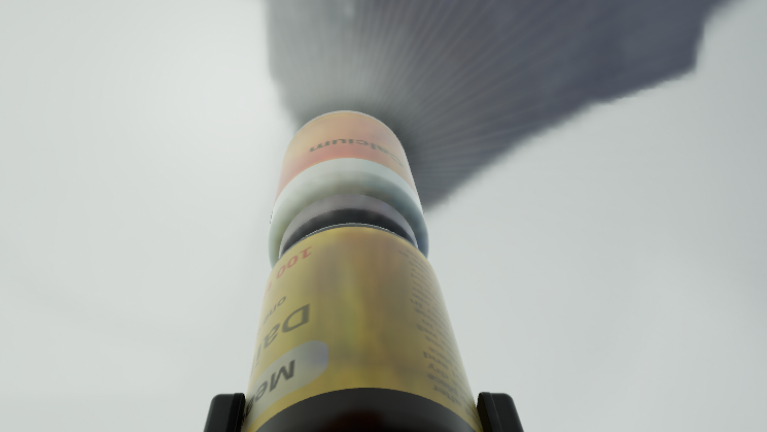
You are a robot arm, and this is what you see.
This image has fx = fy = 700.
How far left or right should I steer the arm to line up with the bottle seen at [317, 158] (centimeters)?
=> 1 centimeter to the left
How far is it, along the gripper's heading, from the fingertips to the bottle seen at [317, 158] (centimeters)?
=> 10 centimeters
